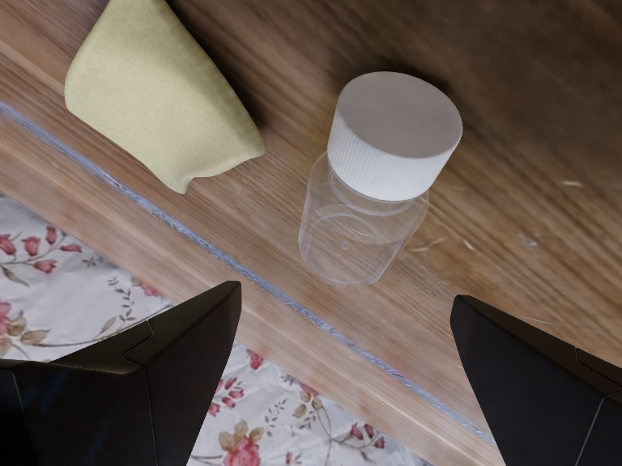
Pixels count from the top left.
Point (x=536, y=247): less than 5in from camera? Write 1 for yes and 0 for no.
0
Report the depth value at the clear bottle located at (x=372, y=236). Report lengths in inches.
4.7
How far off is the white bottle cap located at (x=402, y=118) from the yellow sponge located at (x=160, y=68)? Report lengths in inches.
4.2
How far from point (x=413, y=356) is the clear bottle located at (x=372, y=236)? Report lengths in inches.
8.6
